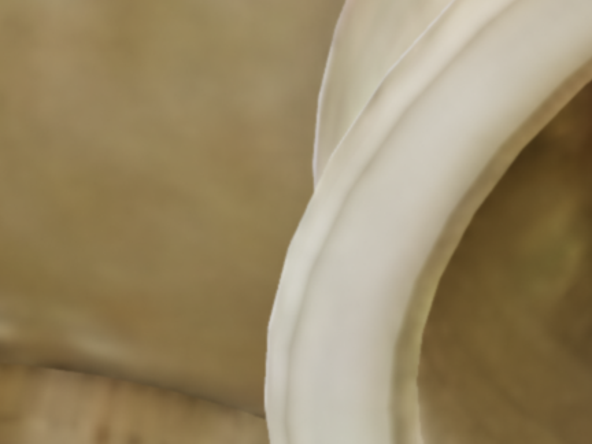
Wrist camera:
The vector from the surface at [529, 418] to the surface at [85, 376] has a length of 3 inches.
The real-world distance between the surface at [489, 174] and the surface at [558, 298] is approximately 3 inches.
As for the surface at [529, 418] and the surface at [489, 174], the farther away is the surface at [529, 418].
